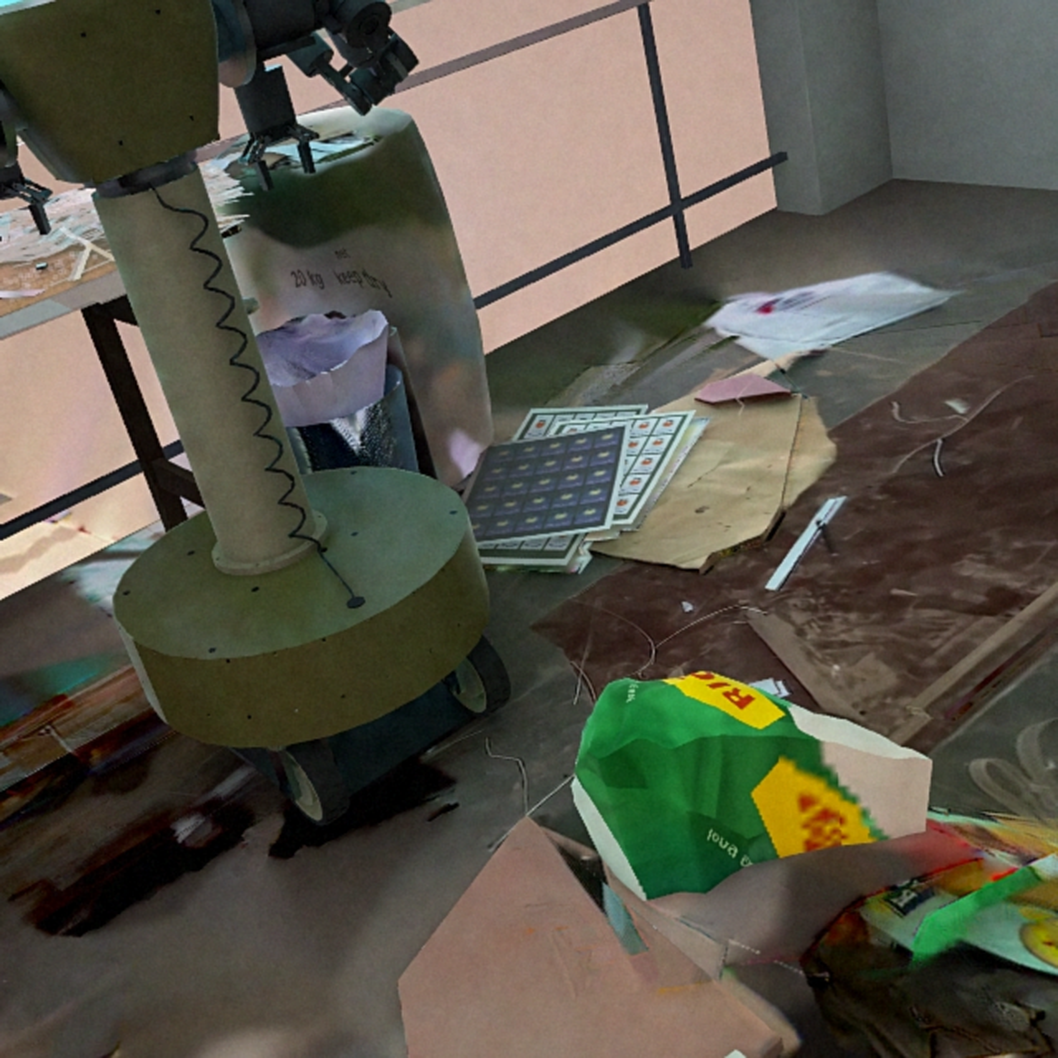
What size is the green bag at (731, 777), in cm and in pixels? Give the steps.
Actual size ≈ 46.2 cm
Endpoints: (573, 796), (925, 755)
Apparent size = √((925 − 573)² + (796 − 755)²) = 354 px
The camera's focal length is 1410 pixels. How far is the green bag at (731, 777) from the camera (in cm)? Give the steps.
Depth = focal length × actual size / apparent size = 1410 × 46.2 / 354 = 184.0 cm
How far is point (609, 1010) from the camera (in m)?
1.71
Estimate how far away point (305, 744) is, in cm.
210.2
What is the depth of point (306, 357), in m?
2.78
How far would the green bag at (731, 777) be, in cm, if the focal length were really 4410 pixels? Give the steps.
Depth = focal length × actual size / apparent size = 4410 × 46.2 / 354 = 575.5 cm
